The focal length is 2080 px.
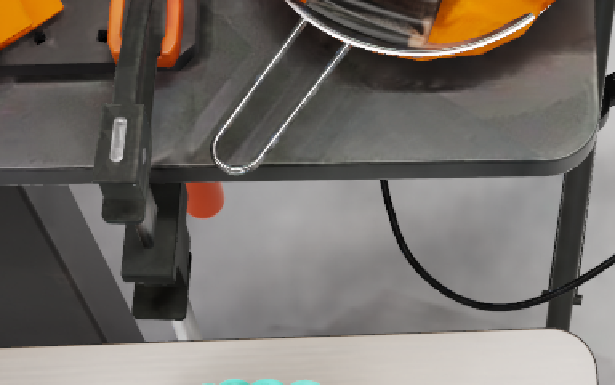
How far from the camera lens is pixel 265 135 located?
815mm

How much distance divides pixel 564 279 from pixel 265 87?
0.539 meters

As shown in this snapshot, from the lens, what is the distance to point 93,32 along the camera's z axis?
0.826 metres

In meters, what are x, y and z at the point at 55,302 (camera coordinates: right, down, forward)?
(-0.145, 0.063, 1.192)

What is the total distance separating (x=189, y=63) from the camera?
82.9 cm

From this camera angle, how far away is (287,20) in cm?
83.4

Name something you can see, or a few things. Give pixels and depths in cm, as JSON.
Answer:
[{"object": "bar clamp", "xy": [128, 141], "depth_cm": 76.7}, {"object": "black ridged slab", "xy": [359, 4], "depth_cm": 81.0}, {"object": "small pan", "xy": [359, 42], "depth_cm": 80.2}]

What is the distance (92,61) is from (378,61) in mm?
113

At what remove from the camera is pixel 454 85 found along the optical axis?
0.818m

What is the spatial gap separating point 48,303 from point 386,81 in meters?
0.429

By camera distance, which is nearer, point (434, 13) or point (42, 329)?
point (434, 13)

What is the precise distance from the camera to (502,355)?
780 millimetres

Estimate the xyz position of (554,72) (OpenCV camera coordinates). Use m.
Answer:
(0.097, -0.047, 0.817)

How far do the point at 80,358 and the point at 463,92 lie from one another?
0.595 ft

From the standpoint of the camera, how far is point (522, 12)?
805mm

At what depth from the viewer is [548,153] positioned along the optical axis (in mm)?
804

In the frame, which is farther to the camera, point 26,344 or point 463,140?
point 26,344
